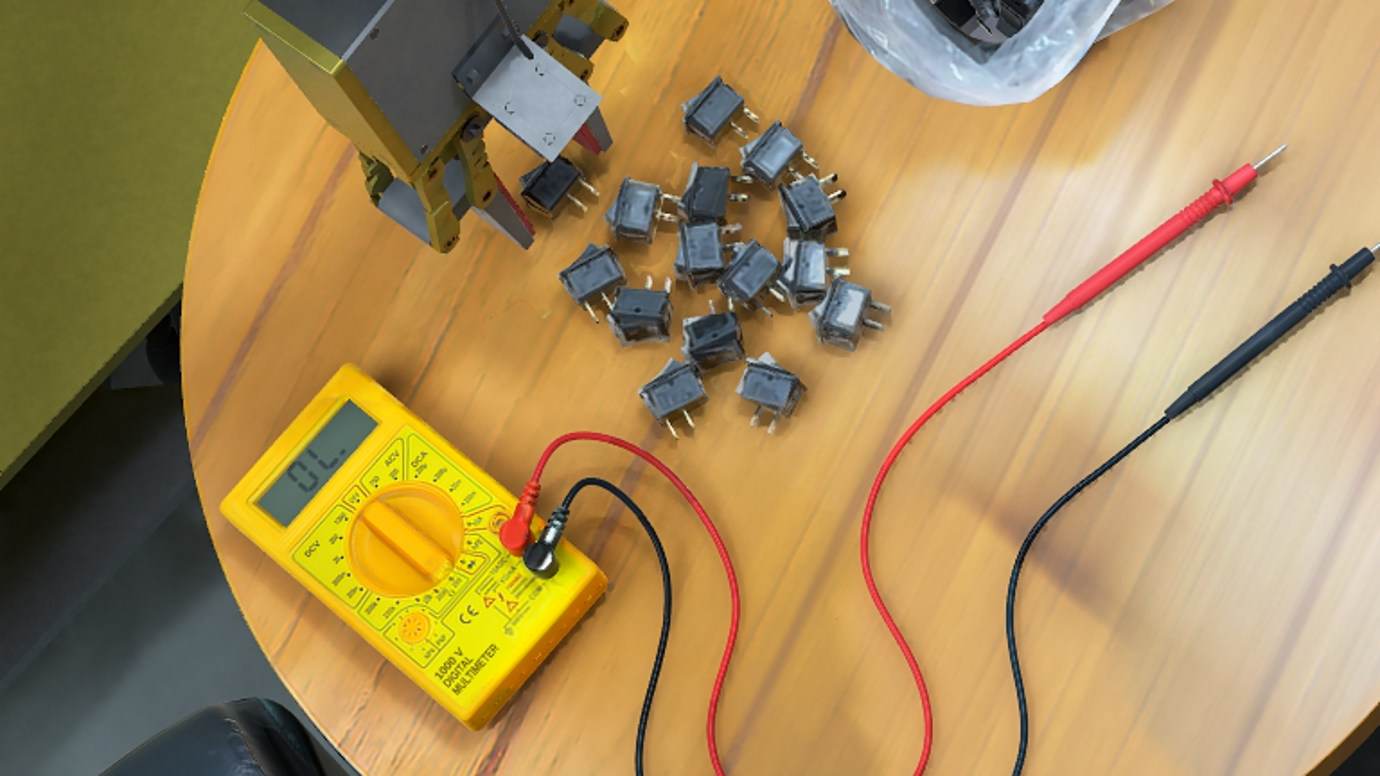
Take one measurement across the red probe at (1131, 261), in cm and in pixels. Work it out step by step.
Actual span ≈ 10.2 cm
Endpoints: (1049, 326), (1284, 143)
Apparent span = √((1284 − 1049)² + (326 − 143)²) = 298 px
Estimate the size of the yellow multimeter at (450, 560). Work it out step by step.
Actual span ≈ 12.5 cm
Endpoints: (291, 422), (553, 650)
Apparent span = √((553 − 291)² + (650 − 422)²) = 347 px
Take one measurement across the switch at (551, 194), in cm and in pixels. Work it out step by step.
Actual span ≈ 2.2 cm
Endpoints: (533, 210), (581, 170)
Apparent span = √((581 − 533)² + (210 − 170)²) = 62 px
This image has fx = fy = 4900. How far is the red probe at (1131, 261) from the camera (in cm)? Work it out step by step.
Depth = focal length × actual span / apparent span = 4900 × 10.2 / 298 = 167.7 cm
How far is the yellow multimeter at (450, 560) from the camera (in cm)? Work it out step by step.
Depth = focal length × actual span / apparent span = 4900 × 12.5 / 347 = 176.5 cm
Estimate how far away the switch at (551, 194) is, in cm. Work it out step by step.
Depth = focal length × actual span / apparent span = 4900 × 2.2 / 62 = 173.9 cm
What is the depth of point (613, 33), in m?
1.657
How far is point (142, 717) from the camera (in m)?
2.312
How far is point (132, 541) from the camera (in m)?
2.173
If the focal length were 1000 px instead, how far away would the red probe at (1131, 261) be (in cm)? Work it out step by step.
Depth = focal length × actual span / apparent span = 1000 × 10.2 / 298 = 34.2 cm
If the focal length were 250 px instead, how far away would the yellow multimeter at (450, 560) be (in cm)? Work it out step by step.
Depth = focal length × actual span / apparent span = 250 × 12.5 / 347 = 9.0 cm
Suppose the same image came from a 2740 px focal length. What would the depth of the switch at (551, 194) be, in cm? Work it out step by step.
Depth = focal length × actual span / apparent span = 2740 × 2.2 / 62 = 97.2 cm
